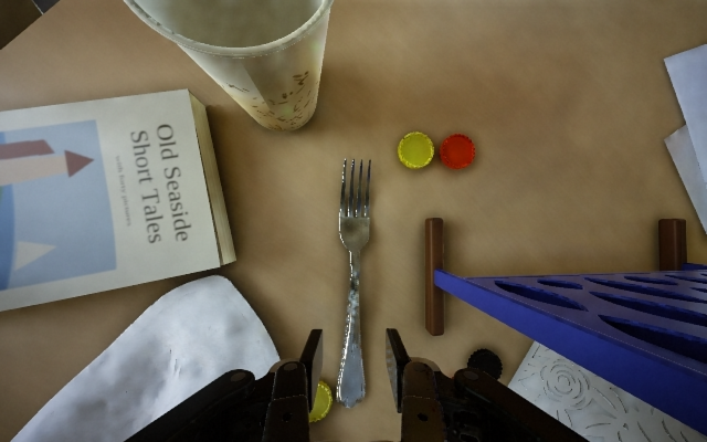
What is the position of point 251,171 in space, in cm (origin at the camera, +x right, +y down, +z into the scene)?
(-8.5, -4.1, 19.4)

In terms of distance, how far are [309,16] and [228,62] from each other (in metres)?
0.082

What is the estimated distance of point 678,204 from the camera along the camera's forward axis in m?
0.245

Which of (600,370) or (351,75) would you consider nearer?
(600,370)

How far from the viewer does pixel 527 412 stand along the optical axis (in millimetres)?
70

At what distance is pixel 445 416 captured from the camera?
8.4cm

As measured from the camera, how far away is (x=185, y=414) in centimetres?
7.0

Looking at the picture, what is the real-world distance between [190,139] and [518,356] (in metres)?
0.335

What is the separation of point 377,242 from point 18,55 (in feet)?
1.019

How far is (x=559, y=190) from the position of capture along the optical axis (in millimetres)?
229

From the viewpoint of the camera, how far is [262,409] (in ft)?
0.274

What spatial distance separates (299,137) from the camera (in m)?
0.199

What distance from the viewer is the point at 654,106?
0.243 metres

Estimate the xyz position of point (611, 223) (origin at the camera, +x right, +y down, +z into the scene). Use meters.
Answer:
(0.261, 0.003, 0.235)

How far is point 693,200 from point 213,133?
0.478 m

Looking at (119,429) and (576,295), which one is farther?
(119,429)

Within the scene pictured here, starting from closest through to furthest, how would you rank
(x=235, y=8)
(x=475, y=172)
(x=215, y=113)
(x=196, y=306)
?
(x=235, y=8), (x=196, y=306), (x=215, y=113), (x=475, y=172)
